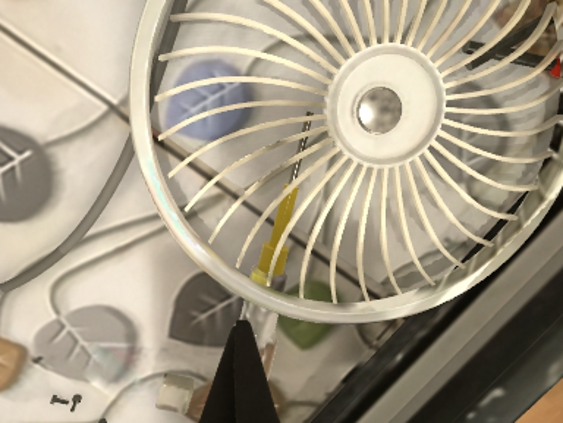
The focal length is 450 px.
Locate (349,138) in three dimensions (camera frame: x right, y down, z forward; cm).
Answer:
(2.6, -2.8, 17.8)

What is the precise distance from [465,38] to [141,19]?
4.84 inches

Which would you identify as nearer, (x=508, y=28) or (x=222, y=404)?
(x=222, y=404)

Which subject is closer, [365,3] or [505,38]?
[365,3]

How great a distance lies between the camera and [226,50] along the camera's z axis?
0.169 m

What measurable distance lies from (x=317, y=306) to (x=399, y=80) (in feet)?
0.340

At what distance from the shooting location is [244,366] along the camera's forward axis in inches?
3.78

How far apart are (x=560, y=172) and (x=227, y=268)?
5.95 inches

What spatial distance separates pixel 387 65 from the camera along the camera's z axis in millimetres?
173

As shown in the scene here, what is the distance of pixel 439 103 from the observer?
0.181 metres

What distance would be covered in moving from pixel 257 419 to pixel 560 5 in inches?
8.00

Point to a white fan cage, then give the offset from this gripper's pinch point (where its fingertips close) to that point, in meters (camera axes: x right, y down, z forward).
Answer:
(390, 102), offset (0.052, -0.074, 0.056)

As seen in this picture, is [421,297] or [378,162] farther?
[421,297]

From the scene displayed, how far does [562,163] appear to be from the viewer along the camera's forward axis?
0.675ft

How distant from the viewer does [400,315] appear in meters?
0.213

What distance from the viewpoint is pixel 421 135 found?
182mm

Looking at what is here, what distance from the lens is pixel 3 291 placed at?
0.207m

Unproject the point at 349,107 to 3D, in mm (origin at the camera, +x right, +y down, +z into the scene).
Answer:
(26, -39, 175)

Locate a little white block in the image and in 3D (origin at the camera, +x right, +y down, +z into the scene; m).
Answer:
[175,395], at (-0.055, 0.096, 0.233)
